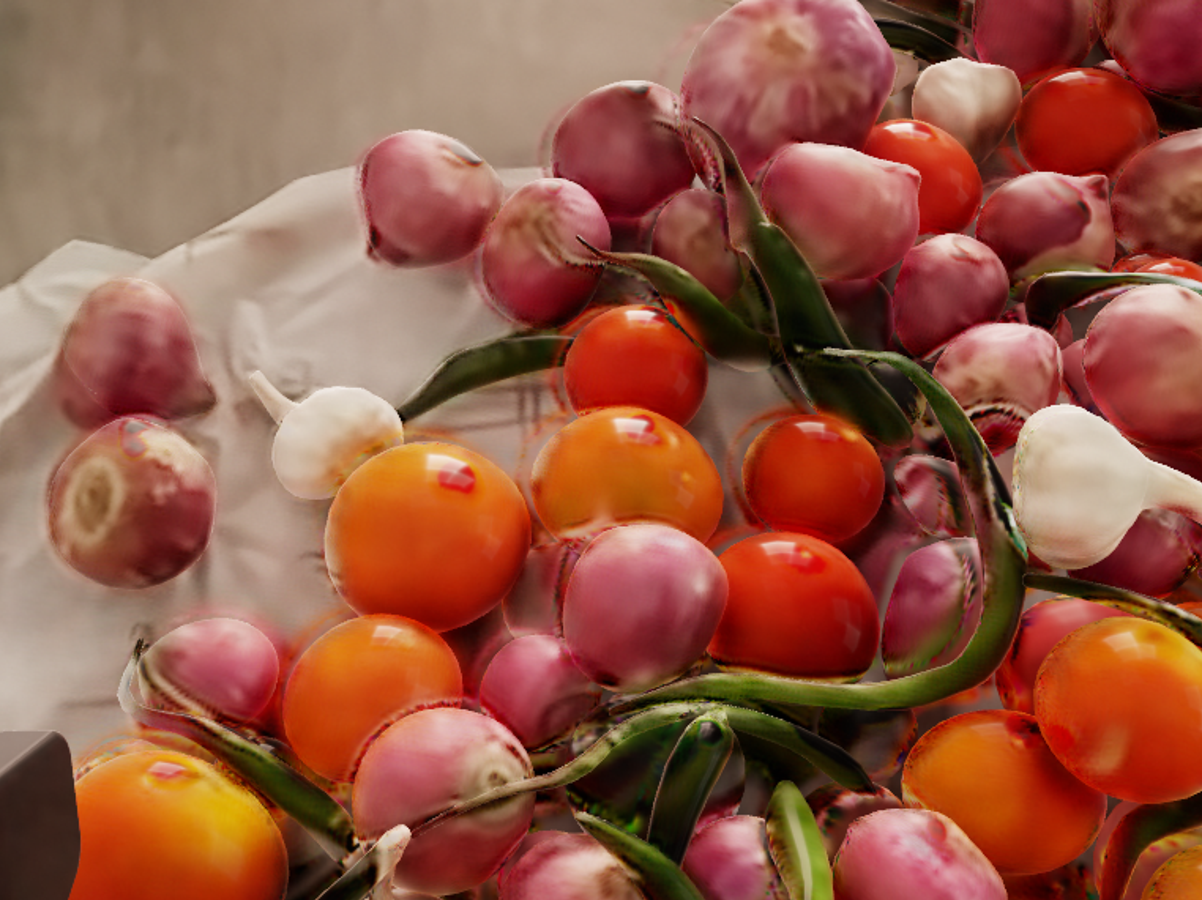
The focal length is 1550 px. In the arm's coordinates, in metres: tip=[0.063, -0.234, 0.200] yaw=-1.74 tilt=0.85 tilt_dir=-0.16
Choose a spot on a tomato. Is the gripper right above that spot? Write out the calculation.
Tomato: pixel (1106, 689)
Going straight down, the gripper lands: below the picture
Offset right in the picture ≈ 0.103 m
Offset up in the picture ≈ 0.098 m
Picture right, in the arm's axes = (cos(yaw), sin(yaw)) = (cos(-1.74), sin(-1.74)) = (-0.168, -0.986)
Picture up, in the arm's axes = (-sin(yaw), cos(yaw)) = (0.986, -0.168)
Move = offset right × picture right + offset up × picture up = 0.103 × (-0.168, -0.986) + 0.098 × (0.986, -0.168) = (0.079, -0.118) m
Target = tip + move = (0.063, -0.234) + (0.079, -0.118) = (0.142, -0.352) m
Distance to move = √(0.079² + (-0.118)²) = 0.142 m
Lined up (within 0.02 m)? 0.142 ≥ 0.02, so no
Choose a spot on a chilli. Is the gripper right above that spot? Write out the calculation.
Chilli: pixel (1073, 587)
Going straight down, the gripper lands: below the picture
Offset right in the picture ≈ 0.105 m
Offset up in the picture ≈ 0.130 m
Picture right, in the arm's axes = (cos(yaw), sin(yaw)) = (cos(-1.74), sin(-1.74)) = (-0.168, -0.986)
Picture up, in the arm's axes = (-sin(yaw), cos(yaw)) = (0.986, -0.168)
Move = offset right × picture right + offset up × picture up = 0.105 × (-0.168, -0.986) + 0.130 × (0.986, -0.168) = (0.111, -0.125) m
Target = tip + move = (0.063, -0.234) + (0.111, -0.125) = (0.174, -0.359) m
Distance to move = √(0.111² + (-0.125)²) = 0.167 m
Lined up (within 0.02 m)? 0.167 ≥ 0.02, so no
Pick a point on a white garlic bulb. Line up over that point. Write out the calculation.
White garlic bulb: pixel (1071, 525)
Going straight down, the gripper lands: below the picture
Offset right in the picture ≈ 0.100 m
Offset up in the picture ≈ 0.135 m
Picture right, in the arm's axes = (cos(yaw), sin(yaw)) = (cos(-1.74), sin(-1.74)) = (-0.168, -0.986)
Picture up, in the arm's axes = (-sin(yaw), cos(yaw)) = (0.986, -0.168)
Move = offset right × picture right + offset up × picture up = 0.100 × (-0.168, -0.986) + 0.135 × (0.986, -0.168) = (0.116, -0.121) m
Target = tip + move = (0.063, -0.234) + (0.116, -0.121) = (0.179, -0.355) m
Distance to move = √(0.116² + (-0.121)²) = 0.168 m
Lined up before the move (within 0.02 m)? 0.168 ≥ 0.02, so no
